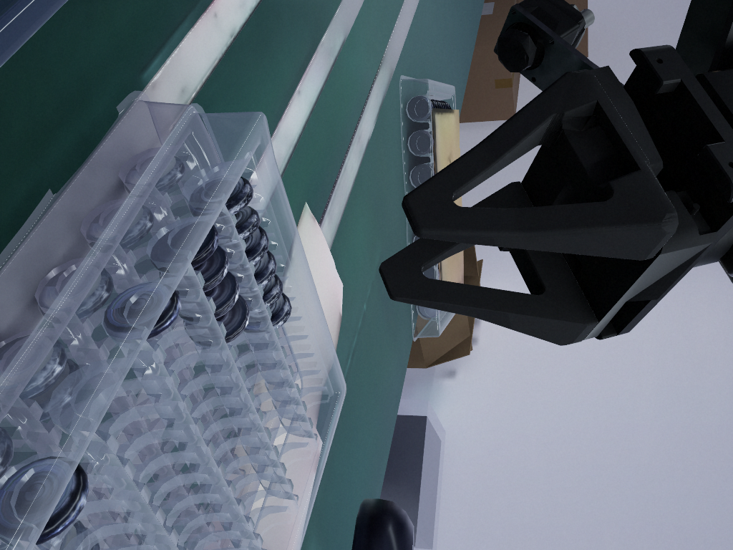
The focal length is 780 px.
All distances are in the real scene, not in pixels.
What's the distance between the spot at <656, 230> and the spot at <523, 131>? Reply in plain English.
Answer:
Approximately 0.053 m.
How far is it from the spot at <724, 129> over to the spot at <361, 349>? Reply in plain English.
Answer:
Approximately 0.783 m.
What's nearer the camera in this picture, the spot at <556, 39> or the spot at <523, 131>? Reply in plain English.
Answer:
I'd say the spot at <523, 131>.
